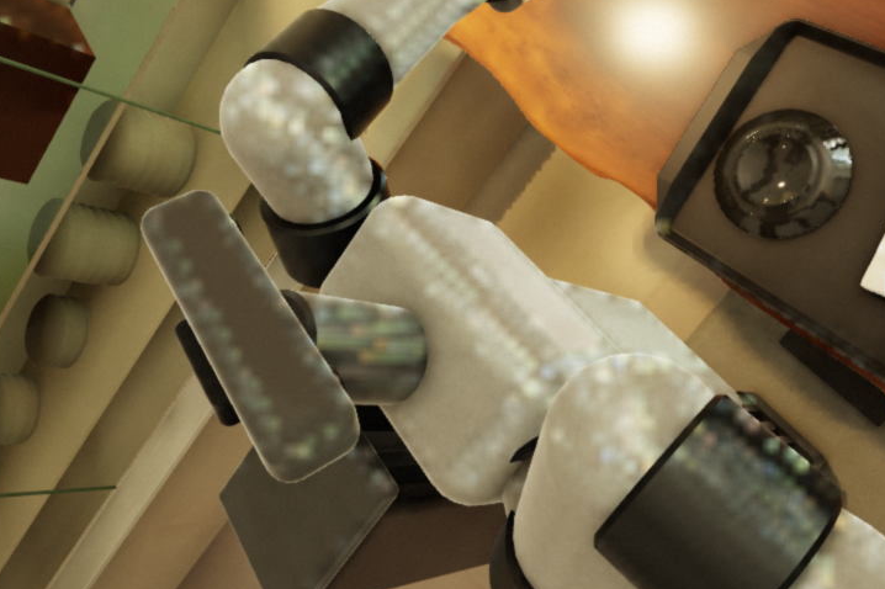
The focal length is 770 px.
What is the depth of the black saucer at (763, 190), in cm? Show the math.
True span: about 15.1 cm
Edge pixels: (713, 173), (851, 173)
Apparent span = 851 - 713 = 138 px
Depth = focal length * true span / apparent span = 770 * 15.1 / 138 = 84.3 cm
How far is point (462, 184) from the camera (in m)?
2.015
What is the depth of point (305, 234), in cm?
54.0
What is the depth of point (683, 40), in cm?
101.0
